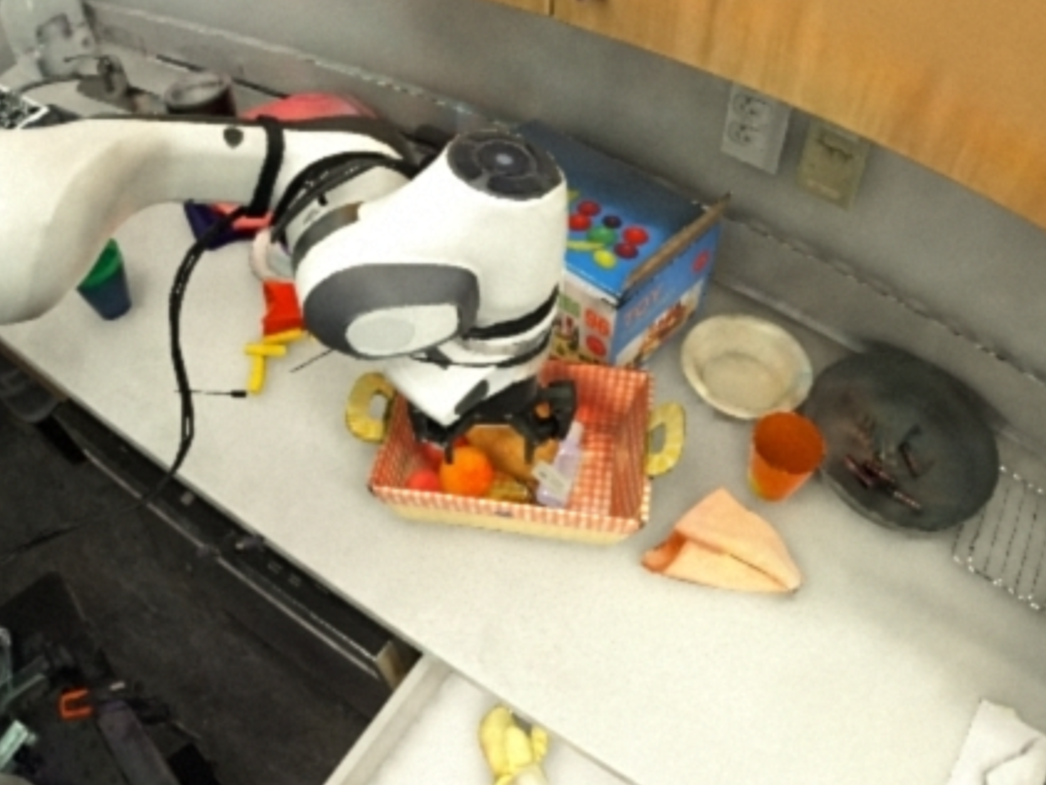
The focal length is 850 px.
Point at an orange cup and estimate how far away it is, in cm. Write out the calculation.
Location: (781, 435)
Edge pixels: (750, 481), (809, 422)
Size in pixels = √((809 - 750)² + (481 - 422)²) = 83 px
Real size ≈ 9.1 cm
Distance = focal length · real size / size in pixels = 850 · 9.1 / 83 = 93.2 cm
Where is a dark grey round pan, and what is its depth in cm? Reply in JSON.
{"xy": [952, 455], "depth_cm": 92.4}
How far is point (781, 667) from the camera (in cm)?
80.6
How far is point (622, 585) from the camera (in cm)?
85.4
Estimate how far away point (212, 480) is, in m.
0.92
